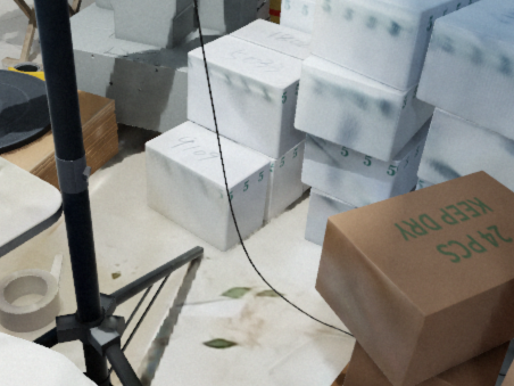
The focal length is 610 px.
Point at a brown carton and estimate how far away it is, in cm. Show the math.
Location: (458, 237)
Opposite edges: (411, 191), (486, 350)
Size in the image = √((486 − 411)² + (350 − 191)²) = 176 px
Physical size ≈ 21.4 cm
Distance = focal length × physical size ÷ size in the image = 610 × 21.4 ÷ 176 = 74.2 cm
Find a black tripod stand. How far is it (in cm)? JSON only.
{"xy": [83, 326], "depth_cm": 81.6}
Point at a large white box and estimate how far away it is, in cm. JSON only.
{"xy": [499, 39], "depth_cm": 94.9}
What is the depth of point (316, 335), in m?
1.185
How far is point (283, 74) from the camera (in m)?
1.289
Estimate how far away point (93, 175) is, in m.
1.542
